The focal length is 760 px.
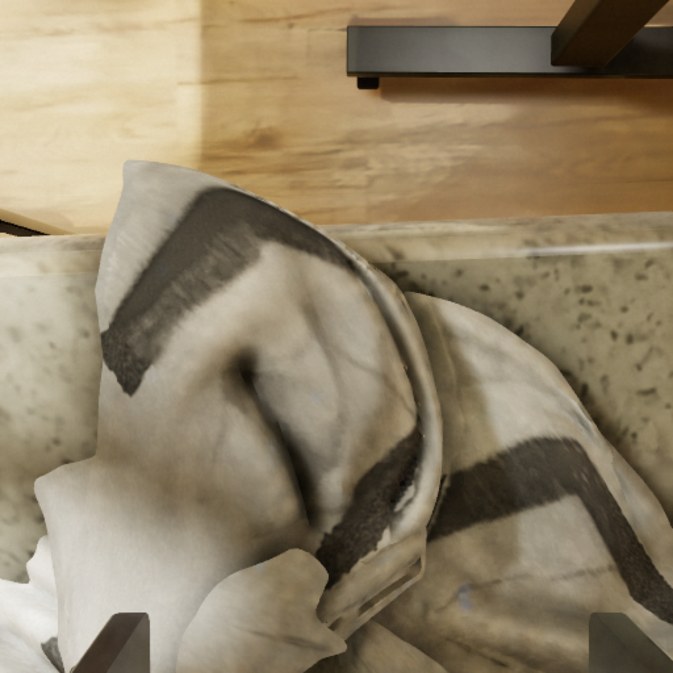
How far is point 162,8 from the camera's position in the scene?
1.11 m

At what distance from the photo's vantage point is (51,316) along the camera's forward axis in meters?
0.23

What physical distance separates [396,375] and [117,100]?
1.03 metres

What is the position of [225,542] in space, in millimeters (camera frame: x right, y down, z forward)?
(-26, 49, 182)

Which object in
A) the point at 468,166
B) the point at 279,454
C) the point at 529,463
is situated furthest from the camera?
the point at 468,166

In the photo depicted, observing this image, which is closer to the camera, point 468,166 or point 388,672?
point 388,672

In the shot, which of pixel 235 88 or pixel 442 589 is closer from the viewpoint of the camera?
pixel 442 589

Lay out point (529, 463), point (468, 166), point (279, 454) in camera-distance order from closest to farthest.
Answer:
1. point (279, 454)
2. point (529, 463)
3. point (468, 166)

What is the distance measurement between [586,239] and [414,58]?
879 mm

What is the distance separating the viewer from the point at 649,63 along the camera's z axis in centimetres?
102.0

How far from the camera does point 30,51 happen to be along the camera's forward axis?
1112 mm

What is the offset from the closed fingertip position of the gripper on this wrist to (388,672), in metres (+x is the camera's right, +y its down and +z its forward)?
(0.006, 0.018, 0.023)

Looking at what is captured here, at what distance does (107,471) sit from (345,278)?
0.08m

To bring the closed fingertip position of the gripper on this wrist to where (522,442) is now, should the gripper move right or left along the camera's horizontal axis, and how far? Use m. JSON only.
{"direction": "right", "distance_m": 0.045}

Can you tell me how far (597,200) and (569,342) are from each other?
943mm

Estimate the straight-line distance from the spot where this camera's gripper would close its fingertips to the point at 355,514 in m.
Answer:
0.03

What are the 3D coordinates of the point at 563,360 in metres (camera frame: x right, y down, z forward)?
(0.067, 0.007, 0.224)

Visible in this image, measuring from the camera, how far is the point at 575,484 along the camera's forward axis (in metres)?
0.21

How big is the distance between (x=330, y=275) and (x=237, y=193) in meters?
0.03

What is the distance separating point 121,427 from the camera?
0.620 feet

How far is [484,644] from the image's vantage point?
0.20 m

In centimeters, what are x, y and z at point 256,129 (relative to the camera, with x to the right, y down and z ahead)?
(-11.5, -29.9, 110.5)

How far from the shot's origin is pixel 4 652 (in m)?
0.21

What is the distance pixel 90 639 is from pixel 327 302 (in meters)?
0.10

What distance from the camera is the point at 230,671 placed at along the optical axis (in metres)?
0.17

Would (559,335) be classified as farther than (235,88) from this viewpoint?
No

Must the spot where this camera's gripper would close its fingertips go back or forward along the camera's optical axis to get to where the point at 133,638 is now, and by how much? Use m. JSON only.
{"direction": "back", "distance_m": 0.025}
